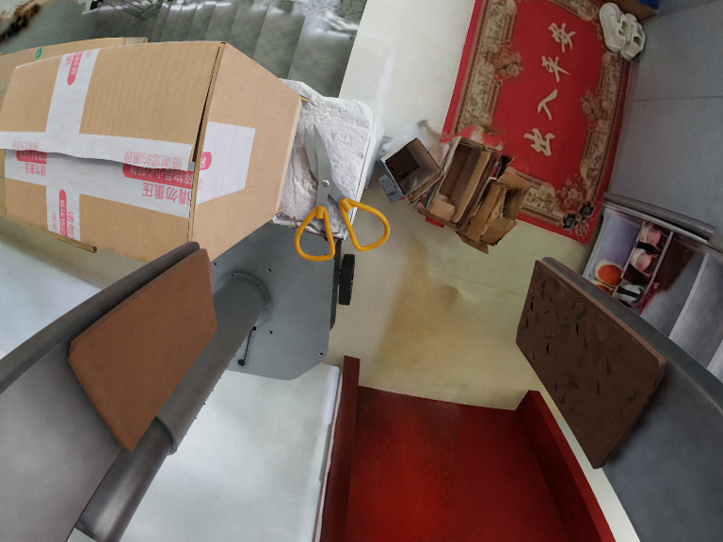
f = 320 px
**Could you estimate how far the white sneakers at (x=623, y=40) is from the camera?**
82.1 cm

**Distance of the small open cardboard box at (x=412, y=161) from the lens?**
117.5 cm

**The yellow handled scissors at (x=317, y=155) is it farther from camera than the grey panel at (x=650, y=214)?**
no

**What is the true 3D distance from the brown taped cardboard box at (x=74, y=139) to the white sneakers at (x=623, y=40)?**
175.2 cm

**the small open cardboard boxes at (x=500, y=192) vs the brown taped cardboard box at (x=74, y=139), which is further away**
the small open cardboard boxes

